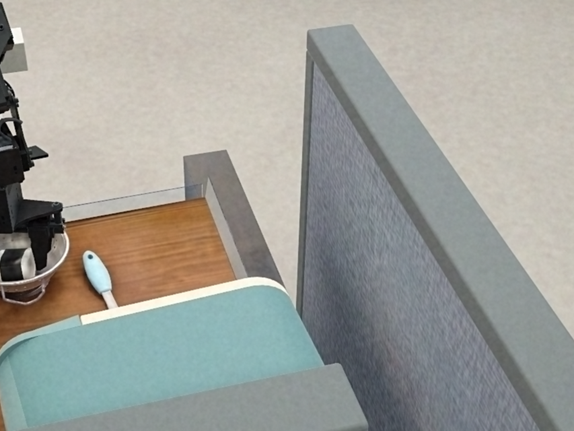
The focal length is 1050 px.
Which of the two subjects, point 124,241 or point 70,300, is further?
point 124,241

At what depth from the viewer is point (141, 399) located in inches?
26.28

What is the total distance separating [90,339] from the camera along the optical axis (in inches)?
27.84

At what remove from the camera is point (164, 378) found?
0.68m

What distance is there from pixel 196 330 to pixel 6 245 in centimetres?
34.1

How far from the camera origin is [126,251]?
100.7 cm

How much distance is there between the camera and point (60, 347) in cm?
70.1

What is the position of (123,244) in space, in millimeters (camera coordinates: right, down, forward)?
(-158, 28, 1015)

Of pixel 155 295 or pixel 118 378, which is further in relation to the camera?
pixel 155 295

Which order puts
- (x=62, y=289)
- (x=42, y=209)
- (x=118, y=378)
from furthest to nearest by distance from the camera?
1. (x=62, y=289)
2. (x=42, y=209)
3. (x=118, y=378)

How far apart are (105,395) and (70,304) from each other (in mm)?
294

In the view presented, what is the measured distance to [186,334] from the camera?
0.71 metres

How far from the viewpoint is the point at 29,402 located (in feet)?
2.21

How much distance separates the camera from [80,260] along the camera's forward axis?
99.6 centimetres

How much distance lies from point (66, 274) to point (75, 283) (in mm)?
17

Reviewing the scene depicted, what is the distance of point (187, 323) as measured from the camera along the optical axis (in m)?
0.72

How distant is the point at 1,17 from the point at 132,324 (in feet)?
0.95

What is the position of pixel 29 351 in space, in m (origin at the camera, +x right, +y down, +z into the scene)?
(-0.172, 0.091, 0.700)

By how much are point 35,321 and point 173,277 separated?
0.436ft

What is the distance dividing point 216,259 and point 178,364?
0.32 meters

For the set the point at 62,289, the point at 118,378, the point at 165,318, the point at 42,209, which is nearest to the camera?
the point at 118,378

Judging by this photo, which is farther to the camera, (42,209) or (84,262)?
(84,262)

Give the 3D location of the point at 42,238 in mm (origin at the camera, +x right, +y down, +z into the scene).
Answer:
(-213, 20, 911)
